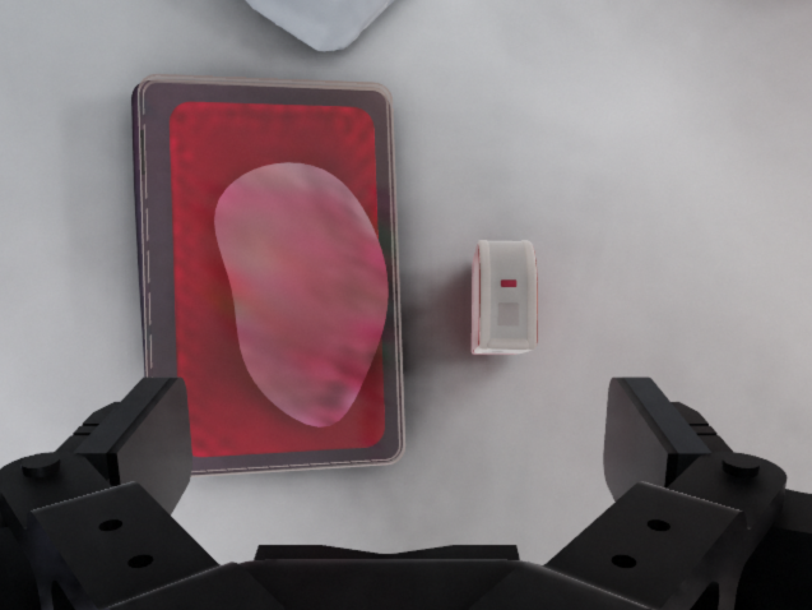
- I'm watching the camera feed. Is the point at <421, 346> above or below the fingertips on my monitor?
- In the shot, the point at <421, 346> is above the fingertips.
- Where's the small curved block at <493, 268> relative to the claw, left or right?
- That's right.
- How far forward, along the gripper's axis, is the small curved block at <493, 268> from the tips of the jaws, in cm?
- Around 7.0 cm to go.
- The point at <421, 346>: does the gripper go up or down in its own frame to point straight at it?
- Go down.
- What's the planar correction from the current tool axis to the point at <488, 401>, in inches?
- To center the point at <488, 401> on the tool axis, the gripper moves 1.2 in to the right and 1.7 in down.
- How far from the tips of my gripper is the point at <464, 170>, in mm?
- Distance is 150 mm.
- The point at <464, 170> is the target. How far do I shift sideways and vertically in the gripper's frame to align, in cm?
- The gripper should go 2.1 cm to the right and 3.4 cm up.
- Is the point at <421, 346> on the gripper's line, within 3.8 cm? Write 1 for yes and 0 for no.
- 1
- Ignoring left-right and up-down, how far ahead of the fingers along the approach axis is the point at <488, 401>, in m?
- Around 0.119 m to go.
